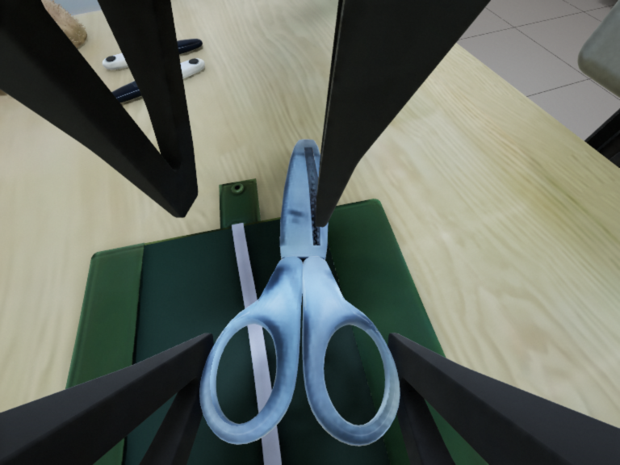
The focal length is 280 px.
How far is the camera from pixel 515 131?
0.281 metres

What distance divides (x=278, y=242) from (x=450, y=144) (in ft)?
0.635

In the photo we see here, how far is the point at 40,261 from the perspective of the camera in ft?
0.688

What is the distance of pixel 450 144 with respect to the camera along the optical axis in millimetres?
271

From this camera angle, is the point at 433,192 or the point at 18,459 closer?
the point at 18,459

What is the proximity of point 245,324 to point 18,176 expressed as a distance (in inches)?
11.48

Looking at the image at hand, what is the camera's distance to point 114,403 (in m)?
0.051

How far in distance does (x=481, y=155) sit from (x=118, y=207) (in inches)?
12.84

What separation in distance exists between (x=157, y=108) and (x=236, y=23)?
39.4 cm

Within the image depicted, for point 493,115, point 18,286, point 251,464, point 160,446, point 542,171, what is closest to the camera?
point 160,446

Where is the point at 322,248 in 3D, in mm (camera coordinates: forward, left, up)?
(113, -5, -6)

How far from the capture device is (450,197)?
24.0 cm

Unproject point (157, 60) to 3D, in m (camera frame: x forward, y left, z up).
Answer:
(0.078, 0.042, 0.048)

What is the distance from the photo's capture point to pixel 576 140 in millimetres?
275

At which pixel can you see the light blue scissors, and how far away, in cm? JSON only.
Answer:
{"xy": [272, 305], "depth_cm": 9.8}

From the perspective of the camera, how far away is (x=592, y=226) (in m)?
0.227

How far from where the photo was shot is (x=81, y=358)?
174 millimetres

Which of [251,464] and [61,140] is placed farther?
[61,140]
